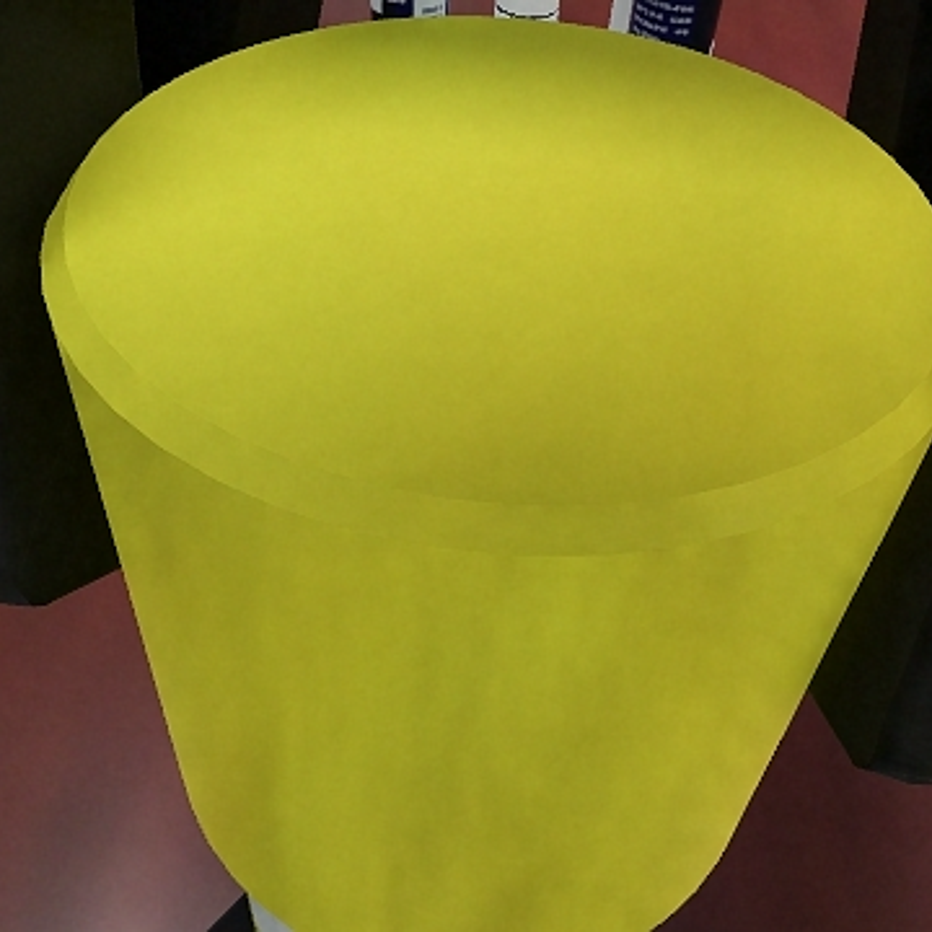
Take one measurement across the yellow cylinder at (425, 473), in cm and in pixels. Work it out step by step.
Actual span ≈ 1.9 cm
Opposite edges: (95, 473), (916, 473)
Span in pixels = 916 - 95 = 821 px
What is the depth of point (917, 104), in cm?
3.6
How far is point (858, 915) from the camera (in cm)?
17.8
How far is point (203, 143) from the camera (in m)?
0.030
